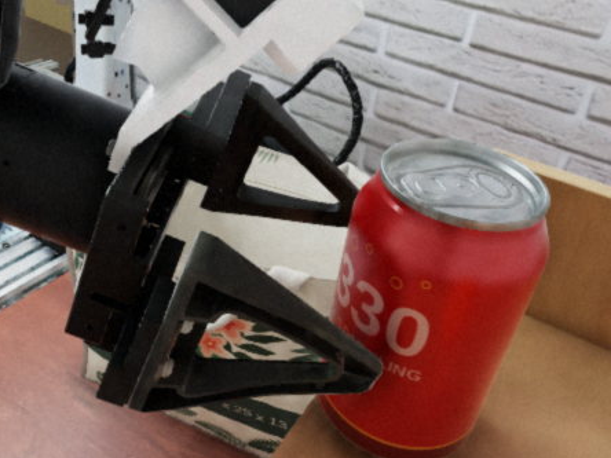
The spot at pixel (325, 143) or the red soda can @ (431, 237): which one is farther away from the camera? The spot at pixel (325, 143)
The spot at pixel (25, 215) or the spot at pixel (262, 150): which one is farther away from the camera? The spot at pixel (262, 150)
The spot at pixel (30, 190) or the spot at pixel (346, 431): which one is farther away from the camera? The spot at pixel (346, 431)
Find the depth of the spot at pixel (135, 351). 19 cm
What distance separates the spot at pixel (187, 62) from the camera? 20 cm
